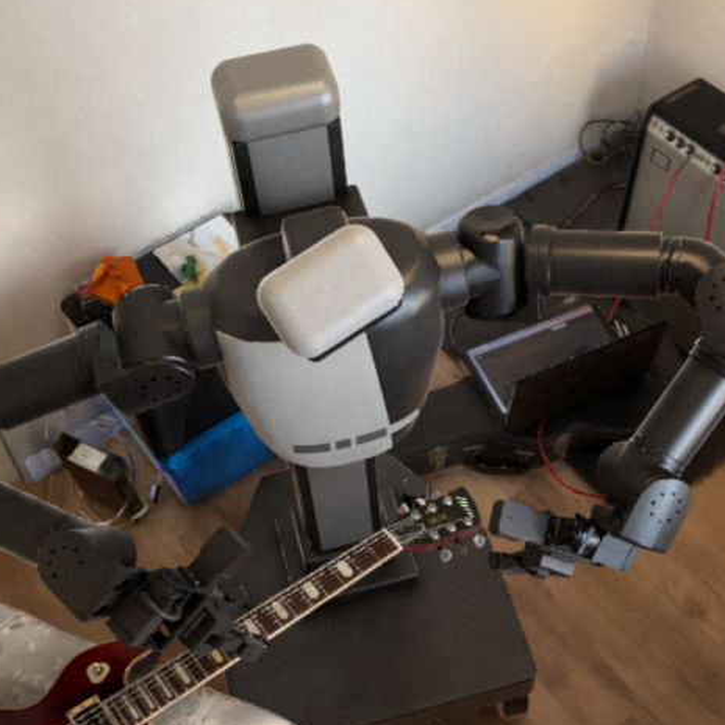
**Tell me the distance from the viewpoint to the black open laptop at x=521, y=392.**
2.64 meters.

**The spot at pixel x=322, y=674 is how far from the camera?**
2.32 meters.

**From the camera, how far is the spot at pixel x=678, y=135?**
2.99 meters.

**What's the z-distance of the spot at pixel x=427, y=427 from the camera?**
2.84 meters.

**depth of the spot at pixel x=86, y=285**
2.60 meters.

